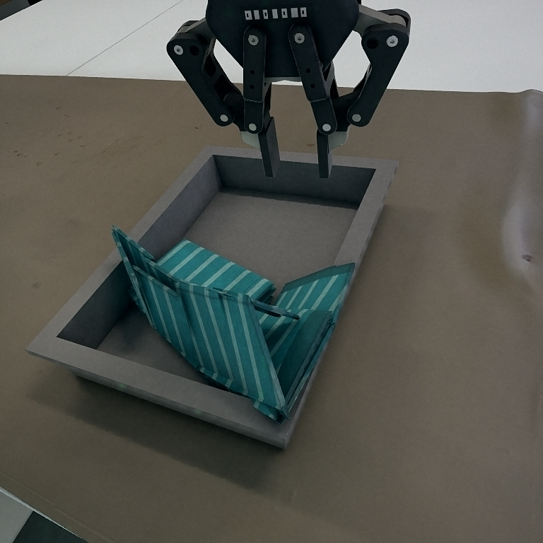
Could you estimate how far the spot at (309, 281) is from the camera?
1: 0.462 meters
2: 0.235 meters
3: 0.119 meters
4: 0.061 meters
1: 0.462 meters
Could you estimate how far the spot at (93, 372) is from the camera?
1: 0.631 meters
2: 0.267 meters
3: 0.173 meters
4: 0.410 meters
4: 0.410 meters
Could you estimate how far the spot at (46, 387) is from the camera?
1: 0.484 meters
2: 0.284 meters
1: 0.484 meters
